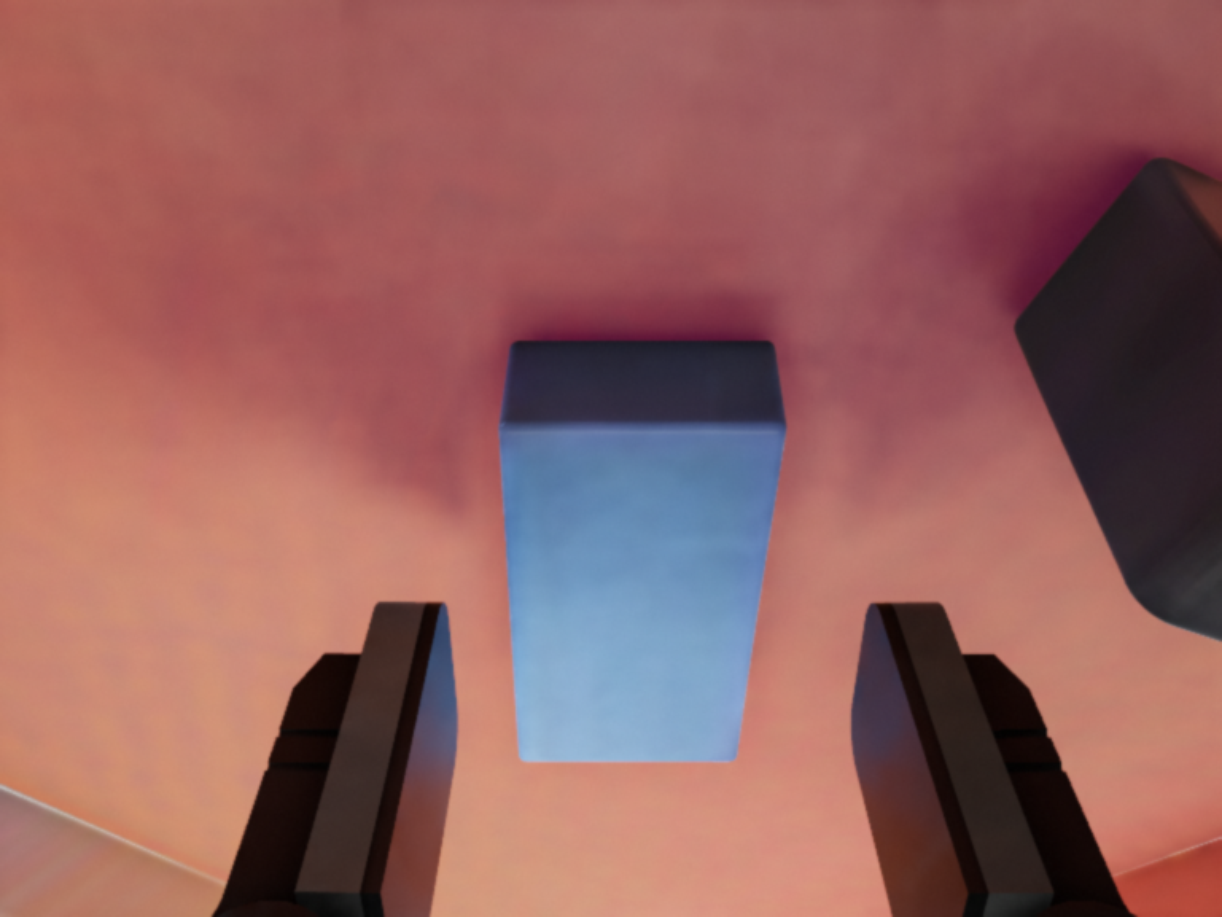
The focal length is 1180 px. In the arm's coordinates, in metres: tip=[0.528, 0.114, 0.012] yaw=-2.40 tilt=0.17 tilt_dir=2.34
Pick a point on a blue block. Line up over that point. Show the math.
Blue block: pixel (654, 565)
Going straight down, the gripper lands at: (653, 585)
Offset right in the image ≈ 0.001 m
Offset up in the image ≈ 0.004 m
Image right, in the arm's axes = (cos(yaw), sin(yaw)) = (cos(-2.40), sin(-2.40)) = (-0.737, -0.675)
Image up, in the arm's axes = (-sin(yaw), cos(yaw)) = (0.675, -0.737)
Move = offset right × image right + offset up × image up = 0.001 × (-0.737, -0.675) + 0.004 × (0.675, -0.737) = (0.002, -0.004) m
New position = tip + move = (0.528, 0.114) + (0.002, -0.004) = (0.530, 0.110) m
Length of the move = √(0.002² + (-0.004)²) = 0.004 m
Lined up to begin with (within 0.02 m)? 0.004 < 0.02, so yes
